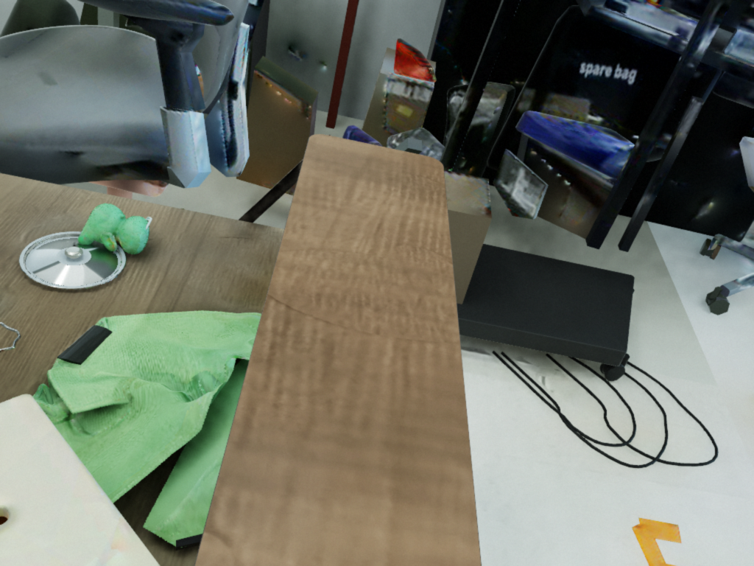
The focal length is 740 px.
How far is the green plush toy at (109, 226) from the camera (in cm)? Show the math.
Real span ~ 6.1 cm
Endpoints: (86, 221), (148, 236)
Apparent span = sqrt((148 - 86)**2 + (236 - 221)**2) = 64 px
Distance = focal length * real span / apparent span = 740 * 6.1 / 64 = 70.5 cm
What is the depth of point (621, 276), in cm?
212.7
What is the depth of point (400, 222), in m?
0.67
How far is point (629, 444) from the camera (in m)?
1.71
